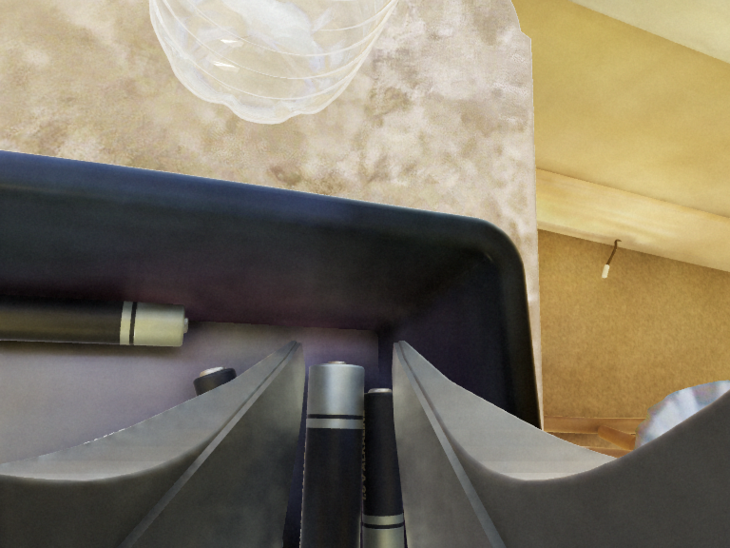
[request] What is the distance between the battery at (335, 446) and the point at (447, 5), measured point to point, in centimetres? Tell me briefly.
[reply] Just about 16.6 cm.
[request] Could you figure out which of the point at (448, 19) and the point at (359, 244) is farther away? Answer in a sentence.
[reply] My answer is the point at (448, 19).
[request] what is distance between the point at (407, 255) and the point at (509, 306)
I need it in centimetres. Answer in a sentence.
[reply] The distance is about 2.5 cm.
